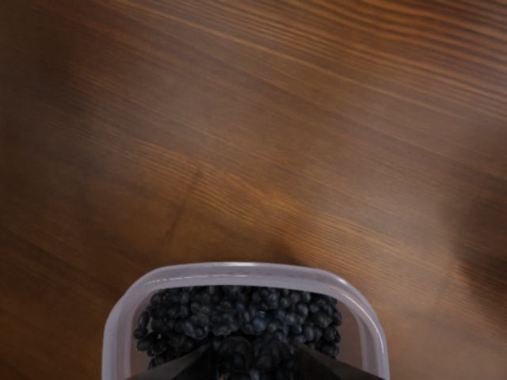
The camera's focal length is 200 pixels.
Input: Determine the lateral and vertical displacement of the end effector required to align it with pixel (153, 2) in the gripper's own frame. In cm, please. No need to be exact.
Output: left 10, up 29
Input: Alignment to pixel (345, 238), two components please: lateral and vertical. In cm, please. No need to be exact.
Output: right 8, up 6
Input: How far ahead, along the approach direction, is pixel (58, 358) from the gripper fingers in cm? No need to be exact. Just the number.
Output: 9
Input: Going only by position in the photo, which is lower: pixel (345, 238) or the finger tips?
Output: the finger tips
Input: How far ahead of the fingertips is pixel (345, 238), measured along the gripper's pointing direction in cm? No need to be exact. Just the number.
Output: 6
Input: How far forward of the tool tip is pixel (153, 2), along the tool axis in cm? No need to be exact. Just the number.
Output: 5
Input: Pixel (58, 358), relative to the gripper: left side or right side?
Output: left
